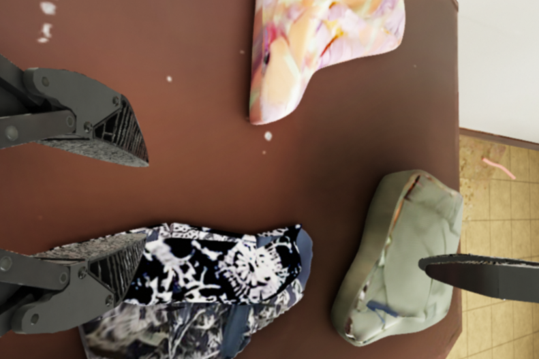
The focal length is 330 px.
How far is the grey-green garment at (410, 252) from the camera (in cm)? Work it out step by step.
Actual size ≈ 26.1 cm
Endpoints: (378, 339), (438, 179)
Size in pixels = √((438 − 378)² + (339 − 179)²) = 171 px
Depth = focal length × actual size ÷ size in pixels = 330 × 26.1 ÷ 171 = 50.4 cm
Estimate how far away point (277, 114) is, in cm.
40.5
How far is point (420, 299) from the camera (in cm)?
49.9
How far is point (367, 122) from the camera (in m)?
0.55
